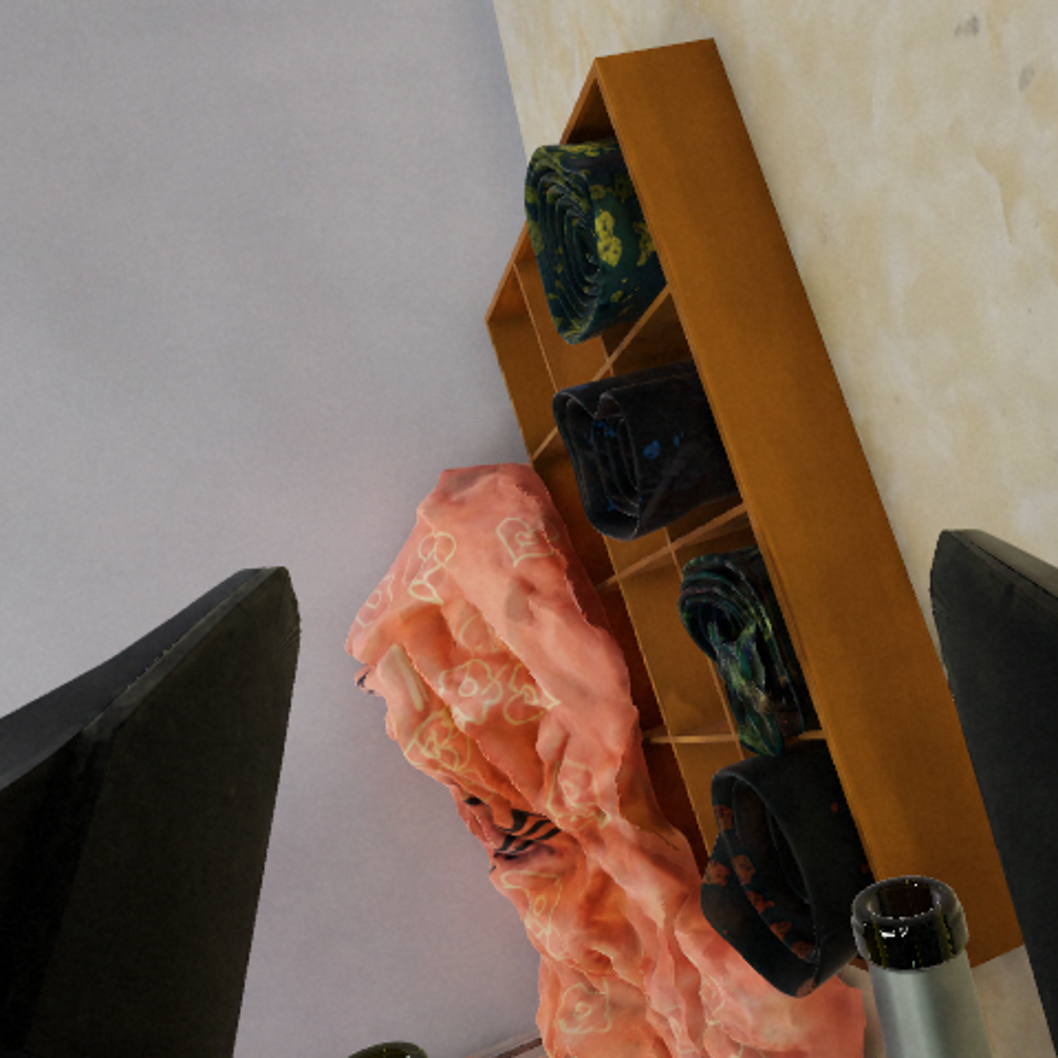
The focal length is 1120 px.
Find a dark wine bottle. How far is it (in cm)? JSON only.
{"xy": [911, 929], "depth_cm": 28.7}
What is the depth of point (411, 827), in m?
0.725
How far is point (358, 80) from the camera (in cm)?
64.9
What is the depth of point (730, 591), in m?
0.401
